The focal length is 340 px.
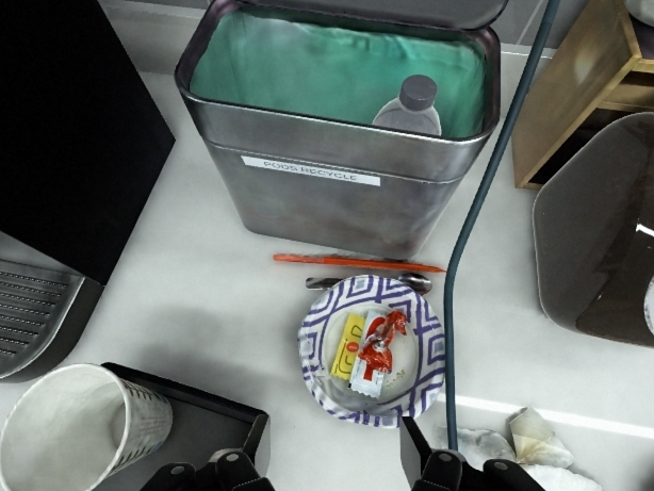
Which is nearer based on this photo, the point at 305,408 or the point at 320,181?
the point at 320,181

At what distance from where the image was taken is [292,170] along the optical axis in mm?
297

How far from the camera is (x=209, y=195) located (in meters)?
0.459

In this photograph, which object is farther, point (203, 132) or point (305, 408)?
point (305, 408)

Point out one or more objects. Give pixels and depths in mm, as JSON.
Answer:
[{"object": "red wrapper", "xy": [382, 332], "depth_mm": 371}, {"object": "paper cup", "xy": [105, 410], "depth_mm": 331}, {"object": "patterned bowl", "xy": [316, 355], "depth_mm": 361}, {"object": "white packet", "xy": [363, 373], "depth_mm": 362}, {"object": "orange stick", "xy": [361, 264], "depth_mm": 409}]

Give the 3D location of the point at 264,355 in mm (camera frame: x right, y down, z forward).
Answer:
(-68, 120, 377)

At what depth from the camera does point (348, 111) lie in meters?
0.397

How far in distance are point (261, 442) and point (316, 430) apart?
223 millimetres

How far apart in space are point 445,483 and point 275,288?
31.0 centimetres

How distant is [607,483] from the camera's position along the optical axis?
33.3cm

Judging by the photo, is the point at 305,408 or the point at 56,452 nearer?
the point at 56,452

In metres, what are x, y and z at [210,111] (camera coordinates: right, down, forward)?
(-0.085, -0.097, 0.249)

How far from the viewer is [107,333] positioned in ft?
1.262

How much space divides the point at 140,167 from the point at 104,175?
0.060 meters

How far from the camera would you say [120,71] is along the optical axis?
1.203 feet

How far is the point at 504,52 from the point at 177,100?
1.522 ft

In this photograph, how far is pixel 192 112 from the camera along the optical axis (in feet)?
0.855

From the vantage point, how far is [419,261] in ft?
1.391
